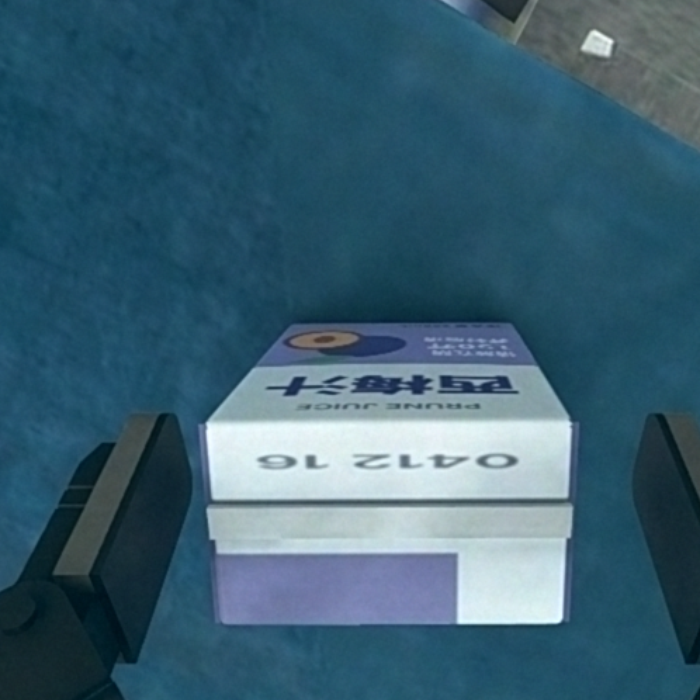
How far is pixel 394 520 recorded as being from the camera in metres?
0.122

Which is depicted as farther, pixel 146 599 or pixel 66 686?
pixel 146 599

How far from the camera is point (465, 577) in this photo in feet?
0.409

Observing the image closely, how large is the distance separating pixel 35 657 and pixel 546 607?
0.080 m

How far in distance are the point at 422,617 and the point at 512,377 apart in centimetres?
4.9

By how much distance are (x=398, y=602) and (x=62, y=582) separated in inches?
2.15

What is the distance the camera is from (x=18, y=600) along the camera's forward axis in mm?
97

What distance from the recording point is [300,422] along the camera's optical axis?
122 millimetres

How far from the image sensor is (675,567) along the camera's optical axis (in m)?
0.112

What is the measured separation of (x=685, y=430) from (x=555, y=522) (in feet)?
0.089

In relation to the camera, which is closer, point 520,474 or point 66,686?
point 66,686

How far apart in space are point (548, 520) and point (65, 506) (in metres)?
0.079

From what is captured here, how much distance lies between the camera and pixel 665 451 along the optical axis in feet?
0.384

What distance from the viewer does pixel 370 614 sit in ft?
0.420

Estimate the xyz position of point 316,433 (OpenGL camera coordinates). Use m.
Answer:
(-0.005, -0.014, -0.121)

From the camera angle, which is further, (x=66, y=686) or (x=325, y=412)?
(x=325, y=412)

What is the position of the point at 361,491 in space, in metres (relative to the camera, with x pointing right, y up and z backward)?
(0.002, -0.024, -0.123)

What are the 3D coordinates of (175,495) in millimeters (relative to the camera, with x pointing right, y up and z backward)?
(-31, -26, -134)

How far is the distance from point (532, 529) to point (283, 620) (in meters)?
0.047

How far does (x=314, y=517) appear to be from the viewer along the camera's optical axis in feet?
0.405

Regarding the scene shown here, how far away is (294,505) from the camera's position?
0.124 meters
